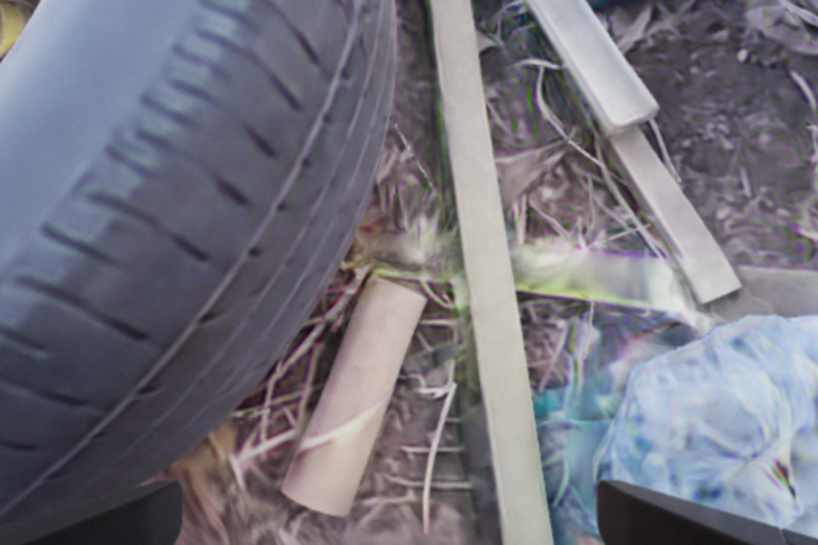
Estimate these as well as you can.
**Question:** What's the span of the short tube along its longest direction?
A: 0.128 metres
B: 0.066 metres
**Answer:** A

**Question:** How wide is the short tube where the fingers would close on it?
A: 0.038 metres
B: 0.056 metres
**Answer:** A

